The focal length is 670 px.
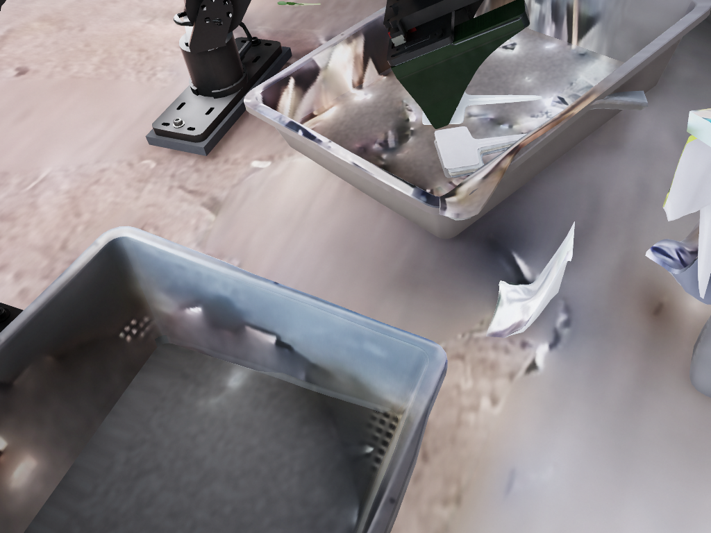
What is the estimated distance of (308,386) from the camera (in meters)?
0.528

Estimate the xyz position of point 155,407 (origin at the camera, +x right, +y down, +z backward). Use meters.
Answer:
(-0.159, 0.112, -0.531)

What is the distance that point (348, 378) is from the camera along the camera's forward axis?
0.507 metres

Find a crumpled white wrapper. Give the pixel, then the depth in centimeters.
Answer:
(514,311), 53.8 centimeters

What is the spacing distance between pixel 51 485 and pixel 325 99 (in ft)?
1.567

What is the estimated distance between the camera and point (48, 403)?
0.484m

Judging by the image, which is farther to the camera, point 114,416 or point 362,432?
point 114,416

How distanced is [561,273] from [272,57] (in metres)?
0.482

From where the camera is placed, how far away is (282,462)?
19.12 inches

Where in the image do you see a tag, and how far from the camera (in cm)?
(473, 99), 56.5 cm

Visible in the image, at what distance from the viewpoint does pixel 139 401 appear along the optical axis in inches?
21.13

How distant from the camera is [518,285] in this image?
0.556 metres

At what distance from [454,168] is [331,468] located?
0.310m

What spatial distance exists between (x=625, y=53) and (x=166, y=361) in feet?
1.889

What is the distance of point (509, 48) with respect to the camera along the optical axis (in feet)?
2.587

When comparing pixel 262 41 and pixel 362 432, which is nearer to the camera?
pixel 362 432

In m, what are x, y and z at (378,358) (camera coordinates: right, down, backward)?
(0.017, 0.067, -0.485)

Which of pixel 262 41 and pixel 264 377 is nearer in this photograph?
pixel 264 377

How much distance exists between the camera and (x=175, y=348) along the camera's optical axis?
571mm
